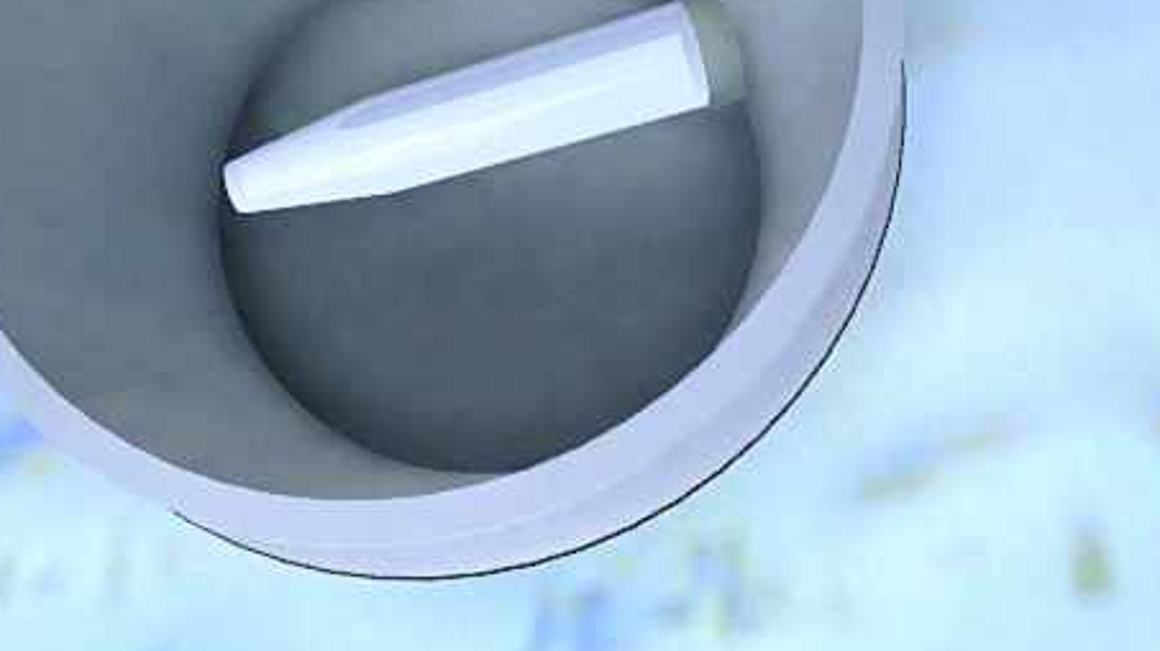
How long do you think the white tapered cylinder is?
a) 1.2 inches
b) 0.7 inches
c) 1.9 inches
c
Distance of the white tapered cylinder from the lens?
a) 3.4 inches
b) 1.7 inches
c) 2.4 inches
a
